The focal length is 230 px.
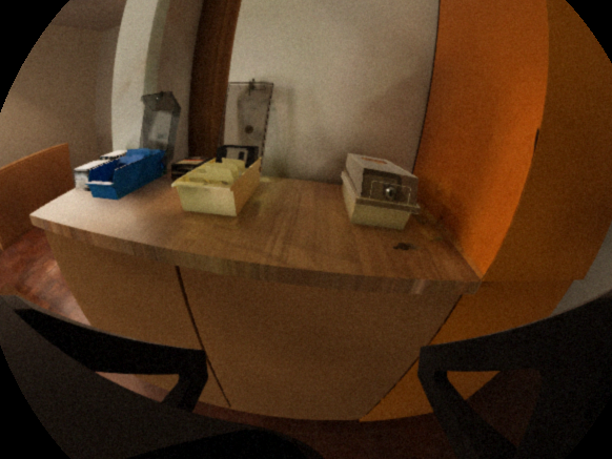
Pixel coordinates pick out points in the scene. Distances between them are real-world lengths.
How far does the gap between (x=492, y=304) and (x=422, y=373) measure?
47.7 cm

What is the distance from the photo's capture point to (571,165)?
0.19 meters

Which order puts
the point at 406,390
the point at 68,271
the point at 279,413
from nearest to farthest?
1. the point at 68,271
2. the point at 406,390
3. the point at 279,413

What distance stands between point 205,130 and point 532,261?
1161mm

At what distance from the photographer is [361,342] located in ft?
1.35

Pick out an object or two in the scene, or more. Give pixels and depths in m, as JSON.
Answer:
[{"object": "blue plastic crate", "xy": [118, 186], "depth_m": 0.414}, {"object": "closed disk box", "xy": [365, 184], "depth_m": 0.382}]

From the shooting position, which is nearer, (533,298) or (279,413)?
(533,298)

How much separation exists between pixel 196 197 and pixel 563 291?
0.99m

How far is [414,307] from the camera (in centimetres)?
36.0

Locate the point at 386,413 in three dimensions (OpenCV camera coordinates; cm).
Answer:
(30.2, 71.9, 66.9)

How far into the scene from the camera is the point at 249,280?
34.5 centimetres

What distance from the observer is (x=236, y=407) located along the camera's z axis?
65.5 centimetres

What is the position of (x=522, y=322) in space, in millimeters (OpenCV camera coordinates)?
(605, 268, 415)

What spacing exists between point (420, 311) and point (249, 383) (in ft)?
1.59

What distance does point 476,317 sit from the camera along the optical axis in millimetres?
391

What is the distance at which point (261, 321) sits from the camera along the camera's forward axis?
39.0 centimetres

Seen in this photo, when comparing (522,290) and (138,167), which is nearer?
(522,290)

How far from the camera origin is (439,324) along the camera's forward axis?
384 mm
